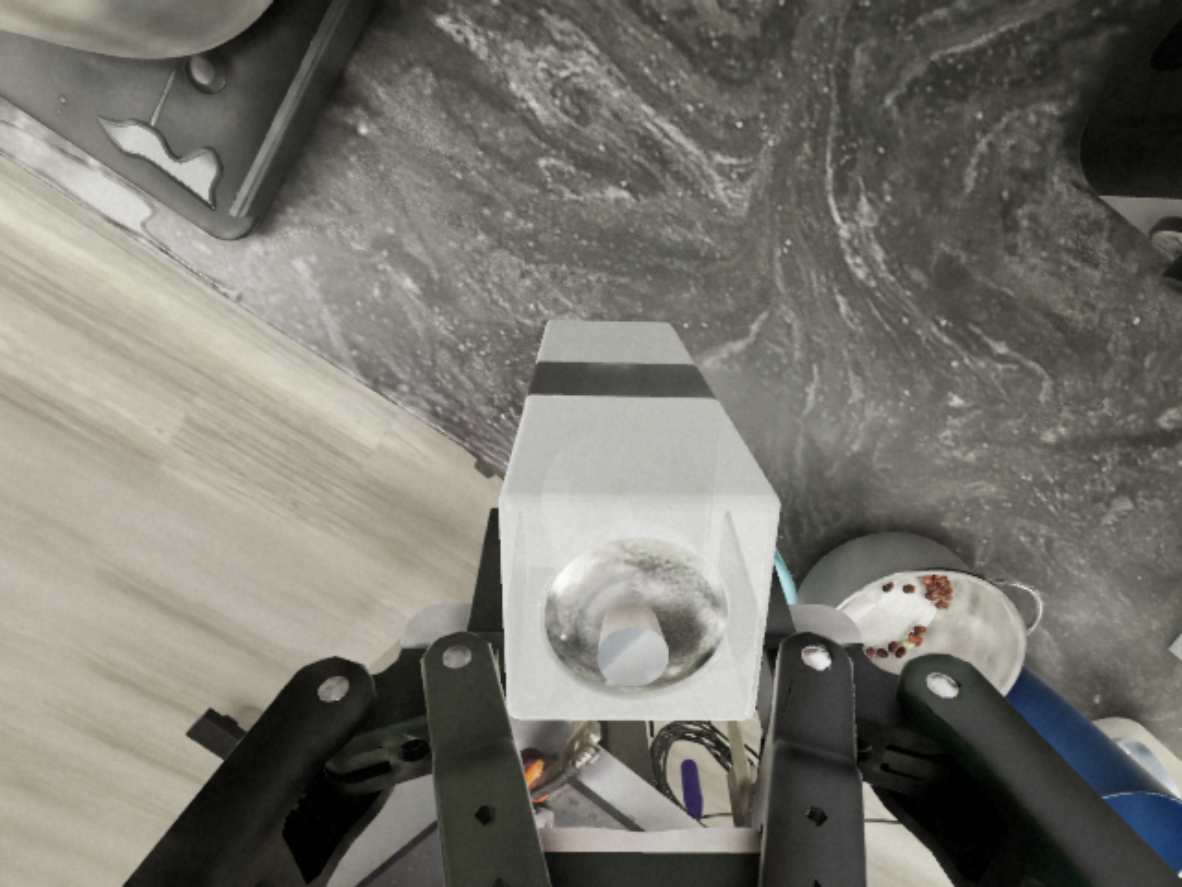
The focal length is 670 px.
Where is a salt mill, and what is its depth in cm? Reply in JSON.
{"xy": [682, 486], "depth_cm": 11.2}
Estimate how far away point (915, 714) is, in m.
0.10
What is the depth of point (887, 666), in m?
0.44
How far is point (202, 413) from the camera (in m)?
1.29
